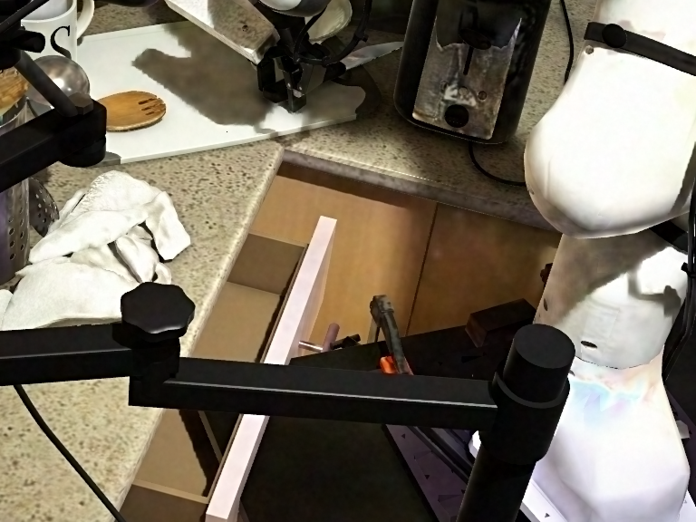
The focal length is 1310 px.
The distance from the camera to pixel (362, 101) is 152 centimetres.
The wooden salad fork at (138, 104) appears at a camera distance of 144 centimetres.
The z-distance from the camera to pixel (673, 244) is 102 centimetres.
